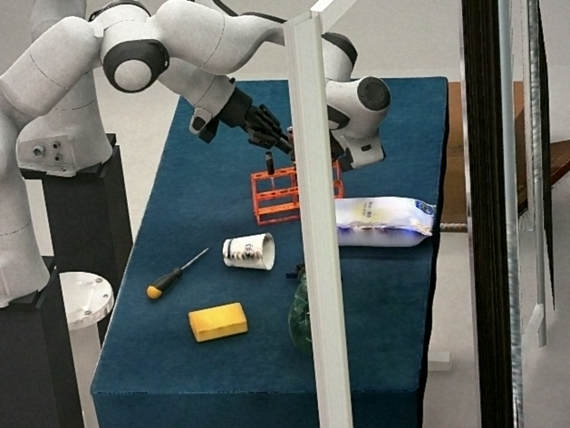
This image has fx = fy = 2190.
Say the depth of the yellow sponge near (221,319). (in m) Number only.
4.12
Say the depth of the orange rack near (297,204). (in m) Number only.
4.51
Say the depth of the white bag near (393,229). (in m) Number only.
4.31
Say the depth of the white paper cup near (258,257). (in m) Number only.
4.27
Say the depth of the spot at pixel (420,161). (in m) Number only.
4.62
